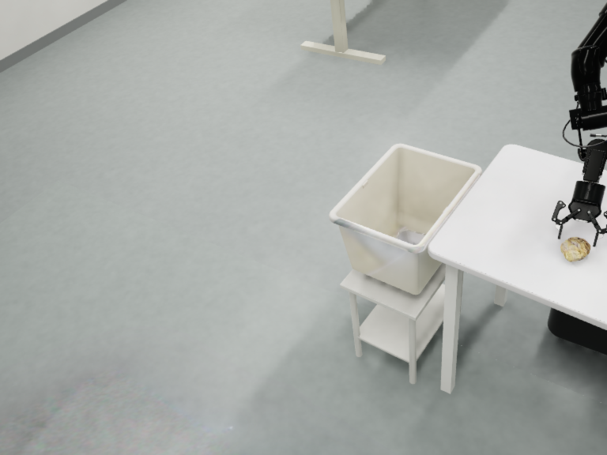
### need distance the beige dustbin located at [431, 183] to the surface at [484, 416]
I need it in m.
0.85

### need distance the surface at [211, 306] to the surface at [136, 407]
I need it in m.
0.54

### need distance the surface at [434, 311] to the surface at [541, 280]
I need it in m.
0.78

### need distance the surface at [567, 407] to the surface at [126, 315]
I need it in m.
1.84

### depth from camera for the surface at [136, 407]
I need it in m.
2.42

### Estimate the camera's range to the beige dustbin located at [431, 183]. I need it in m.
2.20

